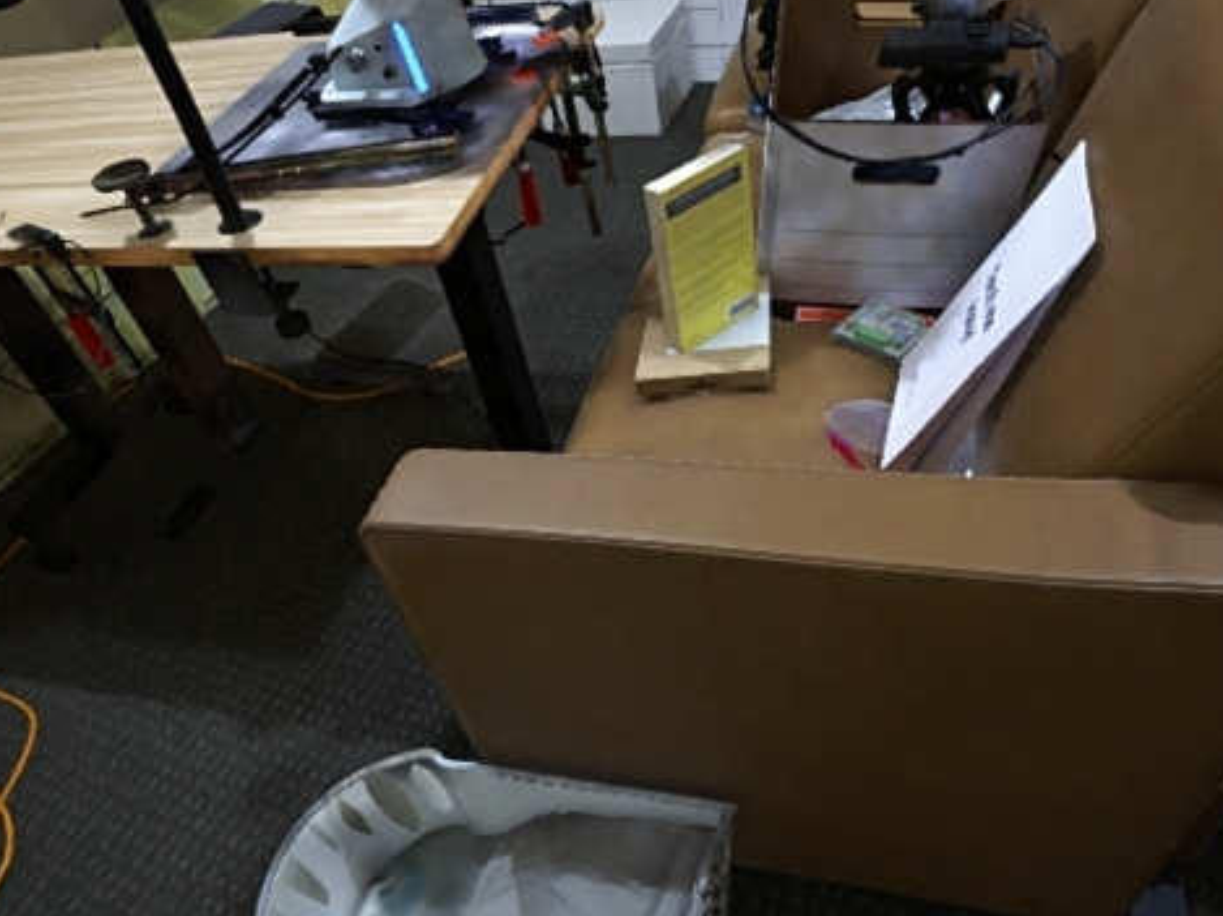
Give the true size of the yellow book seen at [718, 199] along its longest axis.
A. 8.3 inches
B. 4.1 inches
A. 8.3 inches

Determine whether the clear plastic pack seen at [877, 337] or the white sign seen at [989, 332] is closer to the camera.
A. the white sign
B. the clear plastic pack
A. the white sign

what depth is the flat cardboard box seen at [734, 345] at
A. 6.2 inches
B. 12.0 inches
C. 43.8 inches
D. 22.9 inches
C. 43.8 inches

